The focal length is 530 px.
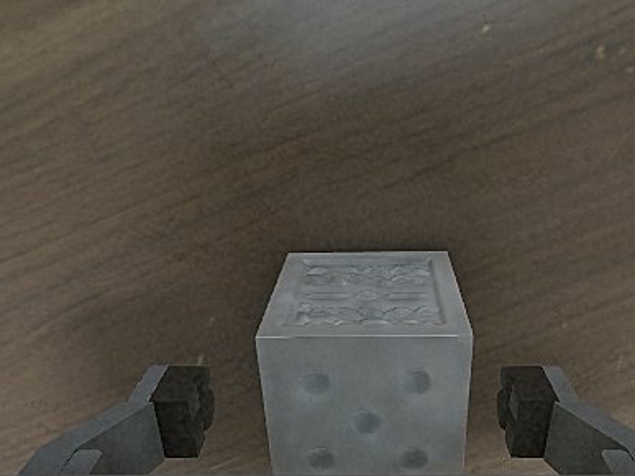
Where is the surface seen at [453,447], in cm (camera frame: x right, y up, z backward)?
(3.7, -5.7, -13.4)

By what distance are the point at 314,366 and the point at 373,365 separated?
1.5cm

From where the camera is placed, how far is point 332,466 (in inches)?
5.55

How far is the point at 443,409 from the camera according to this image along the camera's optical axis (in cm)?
13.0

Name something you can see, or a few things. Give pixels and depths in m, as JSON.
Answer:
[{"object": "small white block", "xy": [381, 317], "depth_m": 0.136}]

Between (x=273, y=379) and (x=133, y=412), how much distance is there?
3.3cm

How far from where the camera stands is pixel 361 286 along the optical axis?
154 millimetres

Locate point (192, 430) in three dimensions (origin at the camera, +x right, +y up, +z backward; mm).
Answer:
(-30, -49, -130)

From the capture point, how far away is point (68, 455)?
10.9 centimetres

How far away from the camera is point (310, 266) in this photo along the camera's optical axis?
16.9cm

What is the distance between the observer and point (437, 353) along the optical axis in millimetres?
125

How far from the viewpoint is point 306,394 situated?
0.436 ft

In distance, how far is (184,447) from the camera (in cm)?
13.0
